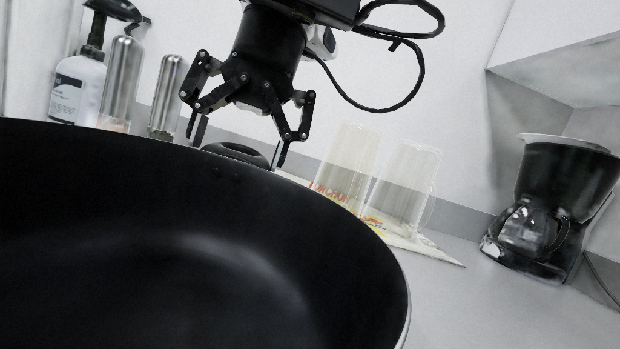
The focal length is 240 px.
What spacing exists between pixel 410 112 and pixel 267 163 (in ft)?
1.83

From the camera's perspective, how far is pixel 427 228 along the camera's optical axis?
0.75 m

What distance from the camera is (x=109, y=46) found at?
1.919 feet

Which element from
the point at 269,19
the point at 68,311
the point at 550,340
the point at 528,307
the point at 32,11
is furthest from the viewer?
the point at 32,11

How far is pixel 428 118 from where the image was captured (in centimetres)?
70.9

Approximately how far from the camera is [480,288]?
1.361ft

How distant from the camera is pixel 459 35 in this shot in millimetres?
675

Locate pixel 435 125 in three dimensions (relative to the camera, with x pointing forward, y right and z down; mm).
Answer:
(716, 369, -145)

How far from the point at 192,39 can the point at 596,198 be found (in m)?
1.01

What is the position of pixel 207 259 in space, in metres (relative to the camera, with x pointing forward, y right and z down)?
(0.244, -0.102, 0.085)

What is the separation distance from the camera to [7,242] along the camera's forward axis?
163 mm

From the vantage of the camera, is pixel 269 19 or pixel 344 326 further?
pixel 269 19

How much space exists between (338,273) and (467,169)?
2.427 ft

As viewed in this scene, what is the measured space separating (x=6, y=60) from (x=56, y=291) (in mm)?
570

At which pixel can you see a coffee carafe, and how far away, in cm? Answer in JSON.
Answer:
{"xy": [521, 234], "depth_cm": 60.0}

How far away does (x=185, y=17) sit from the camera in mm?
592

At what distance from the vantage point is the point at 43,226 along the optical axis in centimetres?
18.0

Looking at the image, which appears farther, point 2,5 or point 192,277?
point 2,5
